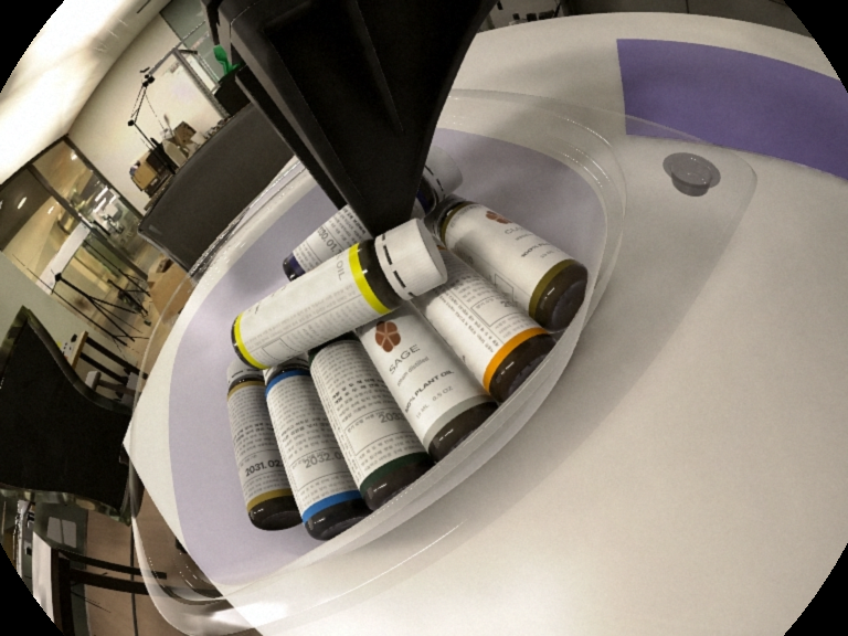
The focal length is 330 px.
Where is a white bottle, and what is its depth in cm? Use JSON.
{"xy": [359, 274], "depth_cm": 9.0}
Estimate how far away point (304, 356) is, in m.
0.131
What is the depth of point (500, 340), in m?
0.083
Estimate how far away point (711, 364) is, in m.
0.076
